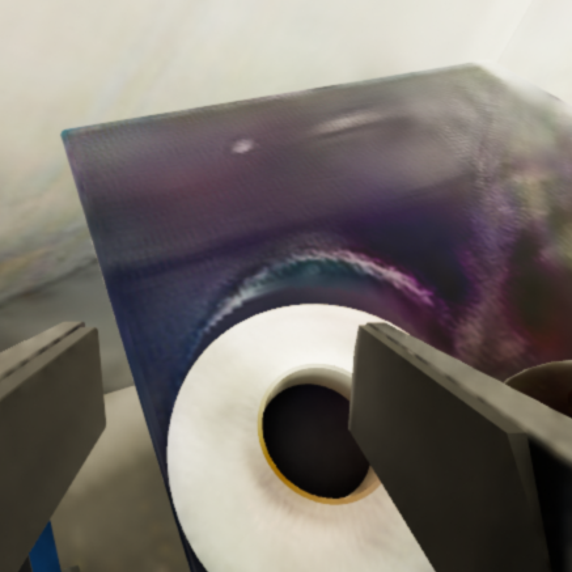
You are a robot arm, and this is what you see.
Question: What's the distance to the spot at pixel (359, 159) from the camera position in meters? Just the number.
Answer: 0.224

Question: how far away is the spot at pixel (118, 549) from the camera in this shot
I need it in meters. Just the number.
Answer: 0.587

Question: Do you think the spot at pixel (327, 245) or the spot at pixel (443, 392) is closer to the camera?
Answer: spot at pixel (443, 392)

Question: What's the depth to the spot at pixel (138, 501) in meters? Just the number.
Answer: 0.640

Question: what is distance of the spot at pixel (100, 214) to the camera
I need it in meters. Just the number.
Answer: 0.164

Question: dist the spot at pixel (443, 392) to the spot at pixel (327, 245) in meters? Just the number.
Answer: 0.133

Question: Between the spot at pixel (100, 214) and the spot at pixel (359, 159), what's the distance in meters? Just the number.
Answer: 0.156

